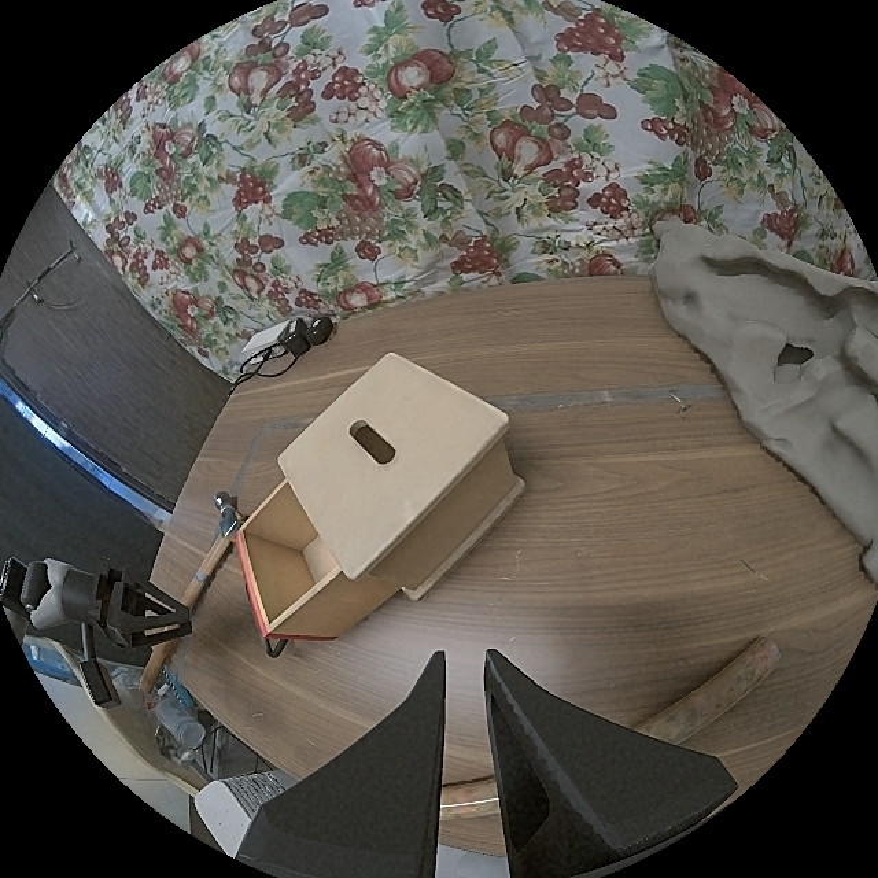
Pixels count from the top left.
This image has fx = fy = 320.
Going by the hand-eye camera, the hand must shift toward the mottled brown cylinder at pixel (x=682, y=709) down.
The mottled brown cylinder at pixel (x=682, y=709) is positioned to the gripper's right.
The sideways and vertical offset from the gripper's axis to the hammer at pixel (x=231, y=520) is 297 millimetres left and 61 millimetres down.
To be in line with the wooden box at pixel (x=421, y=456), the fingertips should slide 19 millimetres left.
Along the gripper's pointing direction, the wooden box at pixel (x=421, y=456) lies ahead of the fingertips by 136 millimetres.
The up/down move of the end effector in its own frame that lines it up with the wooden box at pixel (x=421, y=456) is 50 millimetres up.
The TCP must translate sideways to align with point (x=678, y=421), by 241 millimetres right.
